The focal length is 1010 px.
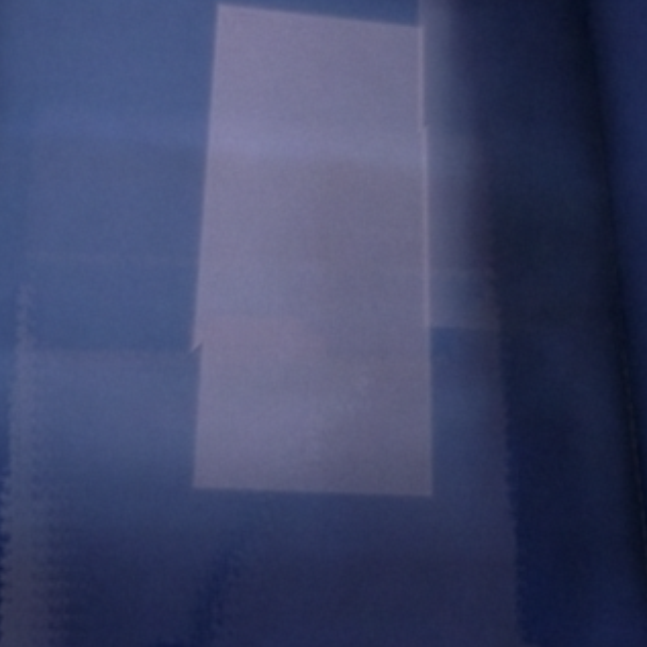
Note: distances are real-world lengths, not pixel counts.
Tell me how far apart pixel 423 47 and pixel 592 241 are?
0.046m

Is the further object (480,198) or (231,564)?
(480,198)

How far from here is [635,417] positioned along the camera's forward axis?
0.530 ft

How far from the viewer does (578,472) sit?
0.158 meters

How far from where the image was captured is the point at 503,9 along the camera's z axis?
7.37 inches

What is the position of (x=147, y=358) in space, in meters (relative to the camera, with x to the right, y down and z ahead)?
(-0.027, 0.005, 0.155)

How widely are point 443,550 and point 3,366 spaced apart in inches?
2.80

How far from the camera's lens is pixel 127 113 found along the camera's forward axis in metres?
0.169

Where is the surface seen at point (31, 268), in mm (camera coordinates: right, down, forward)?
(-45, -8, 157)

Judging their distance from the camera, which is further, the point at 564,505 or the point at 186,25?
the point at 186,25

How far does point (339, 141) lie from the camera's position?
173 mm

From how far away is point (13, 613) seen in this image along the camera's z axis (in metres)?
0.139

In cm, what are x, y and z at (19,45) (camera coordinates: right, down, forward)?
(-5.0, -4.5, 17.0)

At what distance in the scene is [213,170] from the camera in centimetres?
16.7

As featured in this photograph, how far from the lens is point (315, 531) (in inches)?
5.86

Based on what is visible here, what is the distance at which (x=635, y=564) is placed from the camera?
0.154 meters

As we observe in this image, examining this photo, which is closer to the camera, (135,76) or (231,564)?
(231,564)

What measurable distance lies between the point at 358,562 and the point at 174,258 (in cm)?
5.5

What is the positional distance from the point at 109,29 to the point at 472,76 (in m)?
0.063

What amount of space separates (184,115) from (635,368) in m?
0.085
